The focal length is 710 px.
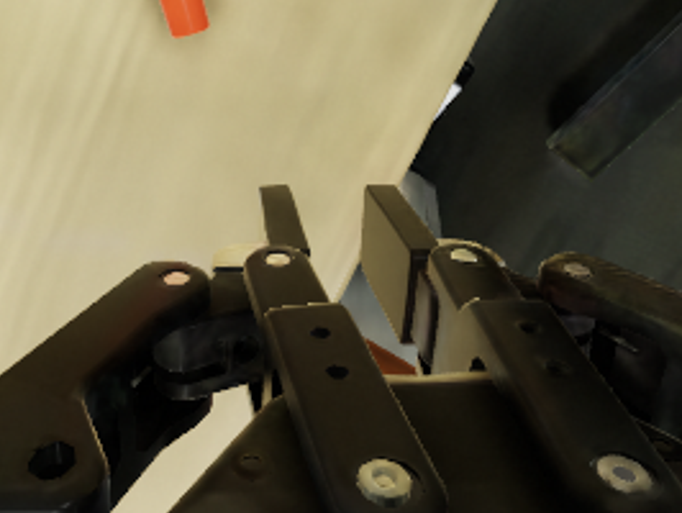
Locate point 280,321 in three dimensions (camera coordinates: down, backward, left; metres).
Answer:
(0.009, -0.101, 0.009)

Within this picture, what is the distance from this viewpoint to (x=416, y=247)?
14.2 cm

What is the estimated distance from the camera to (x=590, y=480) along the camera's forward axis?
0.264 ft

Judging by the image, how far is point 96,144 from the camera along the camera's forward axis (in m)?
0.22

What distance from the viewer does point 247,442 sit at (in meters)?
0.09

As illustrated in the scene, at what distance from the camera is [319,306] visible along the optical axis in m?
0.11

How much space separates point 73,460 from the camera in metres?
0.08

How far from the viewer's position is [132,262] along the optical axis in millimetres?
235

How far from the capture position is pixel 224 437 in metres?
0.27

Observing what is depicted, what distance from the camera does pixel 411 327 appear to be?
148 mm

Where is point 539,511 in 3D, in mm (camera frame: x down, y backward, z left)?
(27, -84, -21)
